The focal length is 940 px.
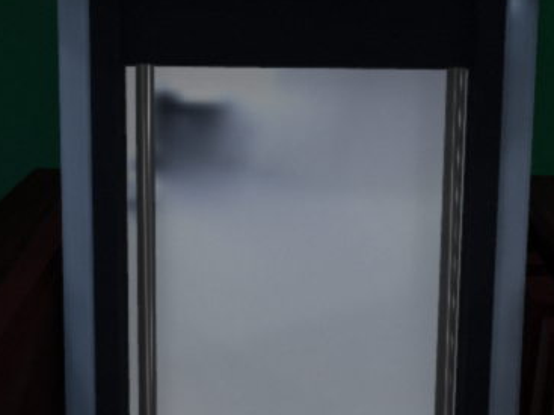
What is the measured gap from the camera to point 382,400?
0.063 meters

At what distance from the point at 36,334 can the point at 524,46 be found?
0.111 ft

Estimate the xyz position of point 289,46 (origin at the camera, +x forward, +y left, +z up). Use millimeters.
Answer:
(58, -1, 10)

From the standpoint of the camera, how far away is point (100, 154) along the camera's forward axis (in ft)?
0.191

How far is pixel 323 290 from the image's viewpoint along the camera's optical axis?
0.062 metres

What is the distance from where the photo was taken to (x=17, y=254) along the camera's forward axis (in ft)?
0.197

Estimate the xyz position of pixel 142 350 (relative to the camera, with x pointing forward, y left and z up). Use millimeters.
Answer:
(60, 9, -9)

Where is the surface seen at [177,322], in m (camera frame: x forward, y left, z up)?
(0.062, 0.007, -0.008)

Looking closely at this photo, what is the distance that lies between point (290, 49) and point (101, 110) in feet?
0.040

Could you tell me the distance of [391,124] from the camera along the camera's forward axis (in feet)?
0.200

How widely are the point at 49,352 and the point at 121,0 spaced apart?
0.073 ft

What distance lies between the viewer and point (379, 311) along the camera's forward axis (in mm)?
62

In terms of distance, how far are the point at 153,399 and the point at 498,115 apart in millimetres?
28

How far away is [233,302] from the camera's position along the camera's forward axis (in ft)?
0.204

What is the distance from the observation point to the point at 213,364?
63mm

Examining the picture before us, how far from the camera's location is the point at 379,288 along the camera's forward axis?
62mm
